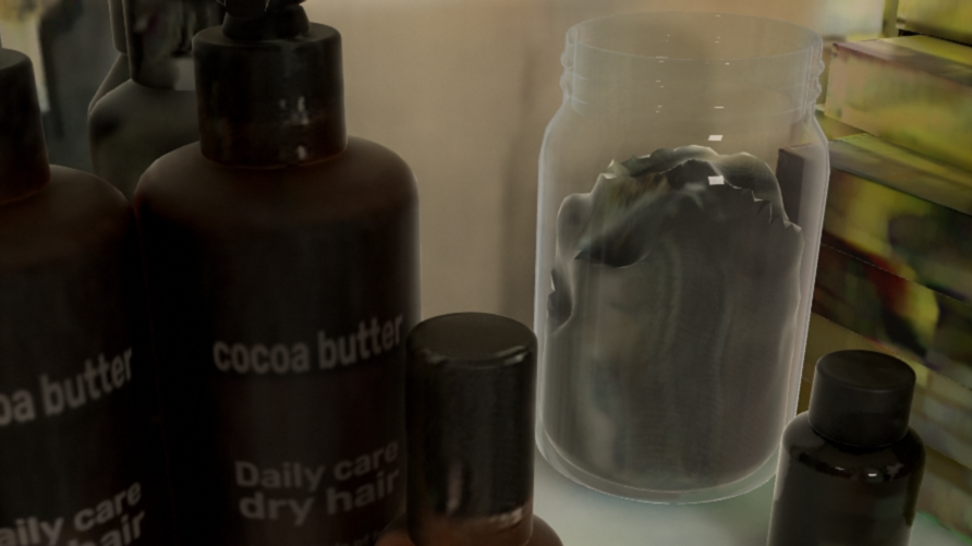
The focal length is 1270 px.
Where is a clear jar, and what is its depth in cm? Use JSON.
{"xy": [725, 135], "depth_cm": 41.6}
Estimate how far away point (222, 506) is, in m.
0.288
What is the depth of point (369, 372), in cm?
27.7
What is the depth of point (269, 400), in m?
0.272
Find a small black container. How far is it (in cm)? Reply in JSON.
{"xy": [845, 500], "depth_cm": 40.6}
